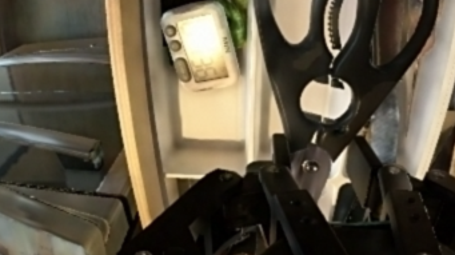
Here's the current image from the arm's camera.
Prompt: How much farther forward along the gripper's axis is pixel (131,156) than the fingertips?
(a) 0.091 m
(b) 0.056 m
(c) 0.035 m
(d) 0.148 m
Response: (a)

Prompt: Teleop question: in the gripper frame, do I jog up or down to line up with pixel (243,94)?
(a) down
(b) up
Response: (a)

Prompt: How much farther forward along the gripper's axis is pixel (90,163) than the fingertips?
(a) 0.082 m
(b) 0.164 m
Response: (b)

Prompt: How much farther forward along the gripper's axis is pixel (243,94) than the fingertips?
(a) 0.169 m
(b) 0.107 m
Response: (a)

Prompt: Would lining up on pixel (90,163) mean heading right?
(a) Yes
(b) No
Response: (b)

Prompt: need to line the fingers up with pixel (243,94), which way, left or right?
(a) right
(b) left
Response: (b)

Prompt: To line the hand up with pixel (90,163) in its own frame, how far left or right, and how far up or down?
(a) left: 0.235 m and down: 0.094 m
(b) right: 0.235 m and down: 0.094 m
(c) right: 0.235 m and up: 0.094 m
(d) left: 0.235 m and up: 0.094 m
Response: (a)

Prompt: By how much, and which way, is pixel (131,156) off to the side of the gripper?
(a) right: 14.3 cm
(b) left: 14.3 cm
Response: (b)

